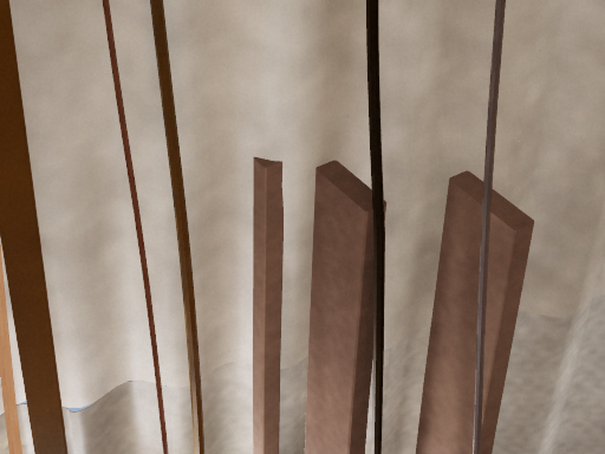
What distance is the dark cable at <375, 136> from the camera at?
A) 35.3cm
B) 142.4cm
C) 17.6cm
D) 70.9cm
Answer:
D) 70.9cm
What distance is the reddish-brown cord at <135, 198> from the camera at?
A) 63.4cm
B) 94.0cm
Answer:
A) 63.4cm
What distance is the thin cord at <488, 186> from the camera at?
A) 37.7cm
B) 101.8cm
C) 62.0cm
D) 23.0cm
Answer:
C) 62.0cm
What distance is pixel <161, 49> from the camera at?
A) 139.9cm
B) 68.2cm
Answer:
B) 68.2cm
What distance is pixel <181, 228> from the camera at?
A) 73.4cm
B) 41.8cm
Answer:
A) 73.4cm
What distance is pixel <162, 44> from the camera at?
A) 32.8cm
B) 68.1cm
Answer:
B) 68.1cm
